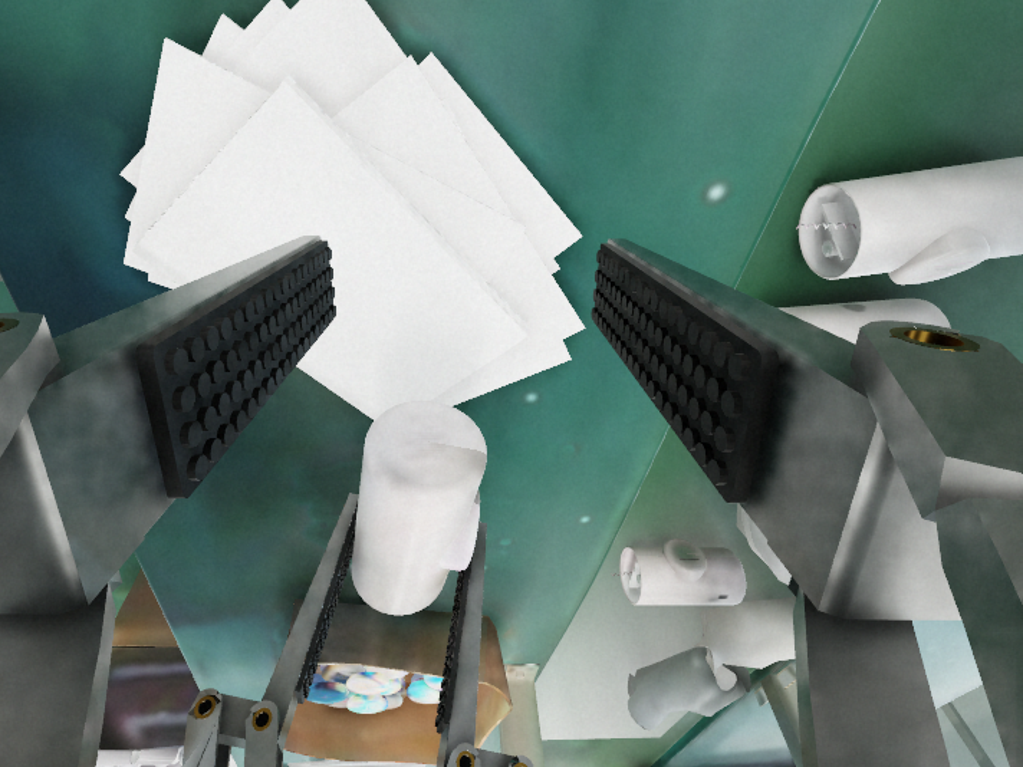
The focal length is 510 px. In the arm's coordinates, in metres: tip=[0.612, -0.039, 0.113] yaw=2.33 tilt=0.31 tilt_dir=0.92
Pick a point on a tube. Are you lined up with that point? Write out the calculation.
Tube: pixel (410, 550)
Where the gripper would land: (455, 157)
Error right in the image ≈ -0.020 m
Error up in the image ≈ -0.111 m
Image right, in the arm's axes = (cos(yaw), sin(yaw)) = (cos(2.33), sin(2.33)) = (-0.688, 0.725)
Image up, in the arm's axes = (-sin(yaw), cos(yaw)) = (-0.725, -0.688)
Move = error right · image right + error up · image up = -0.020 · (-0.688, 0.725) + (-0.111) · (-0.725, -0.688) = (0.094, 0.062) m
New position = tip + move = (0.612, -0.039) + (0.094, 0.062) = (0.706, 0.023) m
Distance to move = √(0.094² + 0.062²) = 0.113 m
Lined up (within 0.02 m)? 0.113 ≥ 0.02, so no
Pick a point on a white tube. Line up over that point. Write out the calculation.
White tube: pixel (871, 236)
Where the gripper would land: (455, 157)
Error right in the image ≈ 0.180 m
Error up in the image ≈ -0.030 m
Image right, in the arm's axes = (cos(yaw), sin(yaw)) = (cos(2.33), sin(2.33)) = (-0.688, 0.725)
Image up, in the arm's axes = (-sin(yaw), cos(yaw)) = (-0.725, -0.688)
Move = error right · image right + error up · image up = 0.180 · (-0.688, 0.725) + (-0.030) · (-0.725, -0.688) = (-0.102, 0.151) m
New position = tip + move = (0.612, -0.039) + (-0.102, 0.151) = (0.510, 0.112) m
Distance to move = √((-0.102)² + 0.151²) = 0.182 m
Already lined up (within 0.02 m)? 0.182 ≥ 0.02, so no
